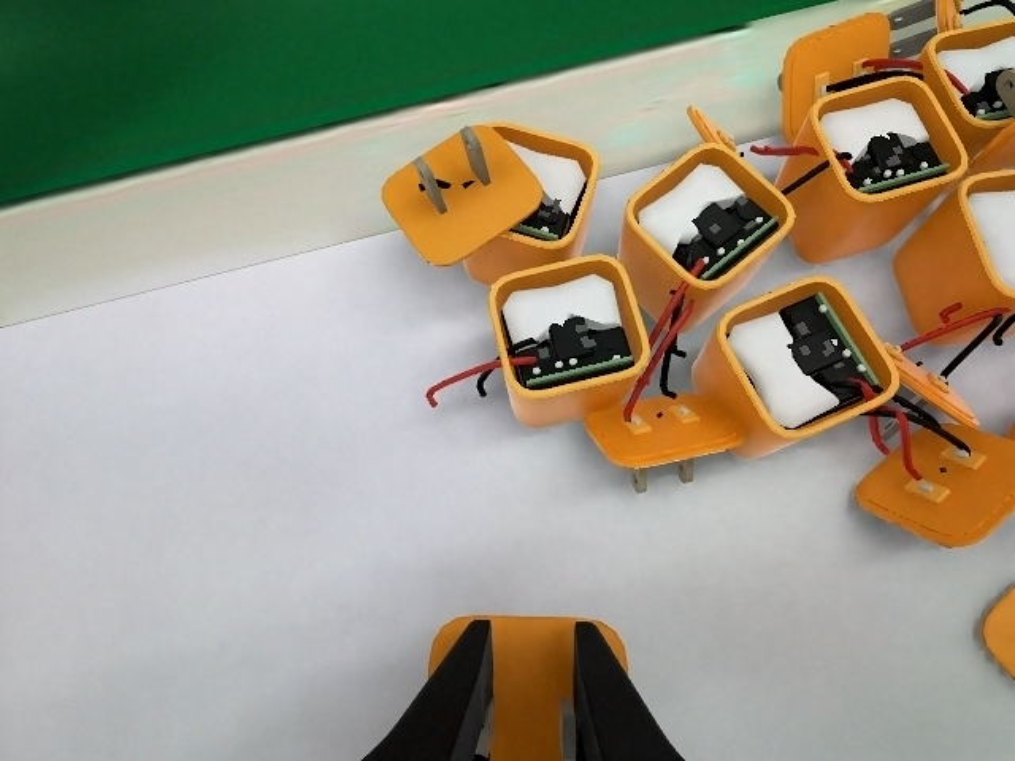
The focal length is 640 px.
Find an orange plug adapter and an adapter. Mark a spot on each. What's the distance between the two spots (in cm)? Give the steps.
Orange plug adapter: at (547, 332), depth: about 15.0 cm
Adapter: at (511, 210), depth: about 15.2 cm
Gap across the image: about 3.0 cm
Depth gap = 15.2 - 15.0 = 0.2 cm
Total distance = sqrt(gap across the image^2 + depth gap^2) = sqrt(3.0^2 + 0.2^2) = 3.0 cm
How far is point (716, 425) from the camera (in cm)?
15.4
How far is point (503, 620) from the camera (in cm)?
10.8
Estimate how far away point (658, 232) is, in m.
0.156
